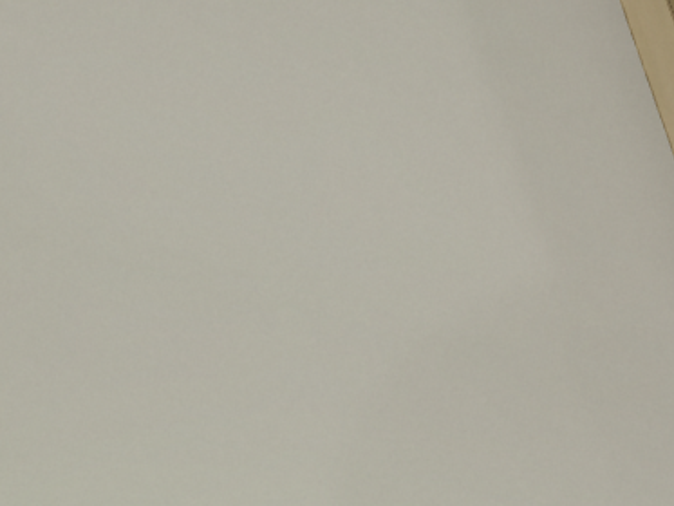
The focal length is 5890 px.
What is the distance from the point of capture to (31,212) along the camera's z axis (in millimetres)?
1184

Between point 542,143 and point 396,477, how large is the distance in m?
0.072

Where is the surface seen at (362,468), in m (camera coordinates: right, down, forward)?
(0.005, 0.042, 1.155)

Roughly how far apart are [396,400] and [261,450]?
29 mm

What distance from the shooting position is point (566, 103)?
1.162 m

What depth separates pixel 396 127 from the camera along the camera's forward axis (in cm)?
117.0

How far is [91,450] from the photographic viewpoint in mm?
1169

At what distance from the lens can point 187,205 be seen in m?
1.176

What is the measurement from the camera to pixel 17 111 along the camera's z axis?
118.9 centimetres

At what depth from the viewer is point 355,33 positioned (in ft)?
3.859

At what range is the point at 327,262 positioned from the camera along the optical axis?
3.827 ft

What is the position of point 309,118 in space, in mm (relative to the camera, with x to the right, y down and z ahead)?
(-5, -27, 1174)

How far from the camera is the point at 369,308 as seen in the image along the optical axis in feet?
3.814

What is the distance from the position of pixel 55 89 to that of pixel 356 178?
66 mm

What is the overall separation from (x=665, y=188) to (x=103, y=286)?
0.115m

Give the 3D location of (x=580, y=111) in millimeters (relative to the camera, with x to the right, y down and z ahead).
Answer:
(48, -28, 1161)
